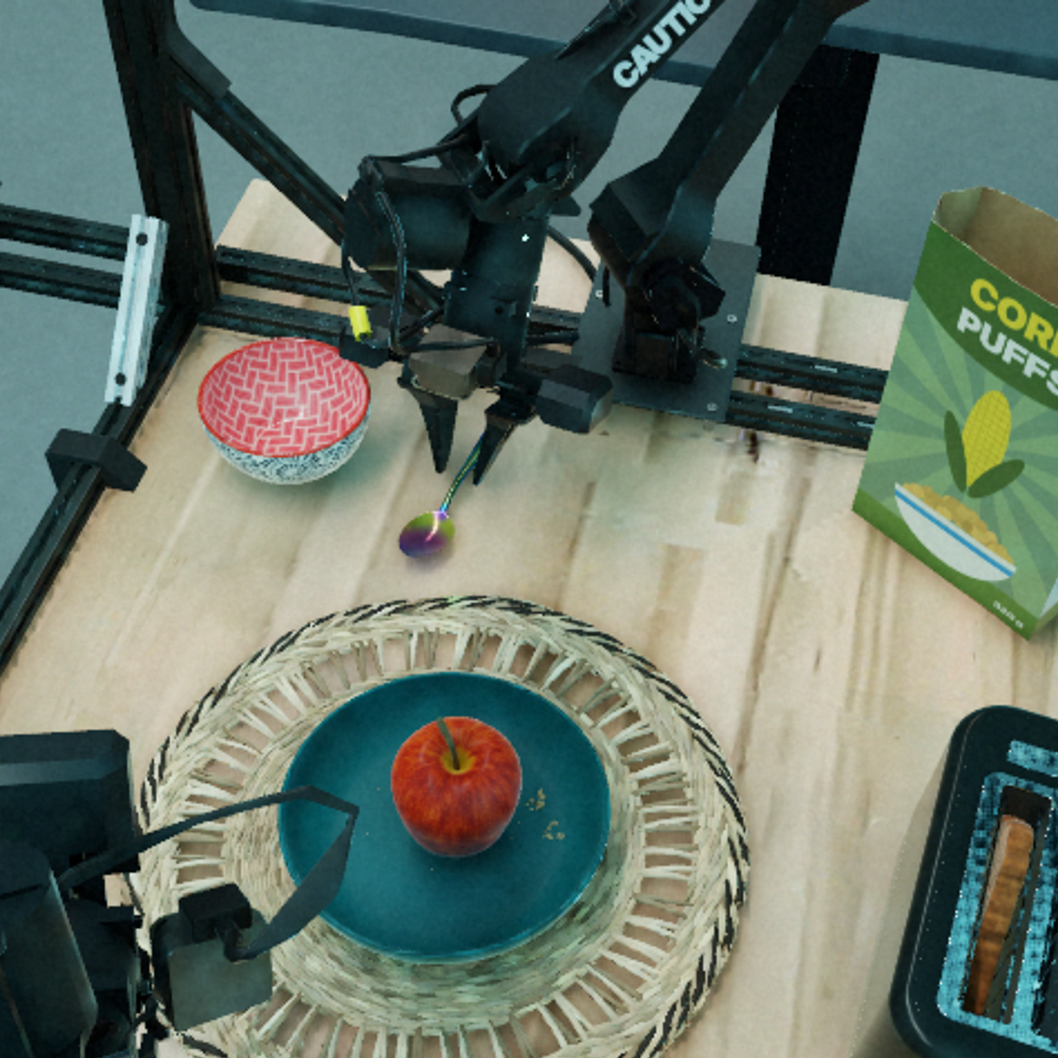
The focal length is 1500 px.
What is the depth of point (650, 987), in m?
0.873
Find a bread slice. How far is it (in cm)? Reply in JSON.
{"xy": [1016, 835], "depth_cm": 75.4}
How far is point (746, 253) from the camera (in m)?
1.254
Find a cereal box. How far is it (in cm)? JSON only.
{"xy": [1010, 474], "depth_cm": 98.1}
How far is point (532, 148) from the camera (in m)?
0.927
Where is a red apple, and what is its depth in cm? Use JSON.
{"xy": [434, 784], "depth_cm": 84.1}
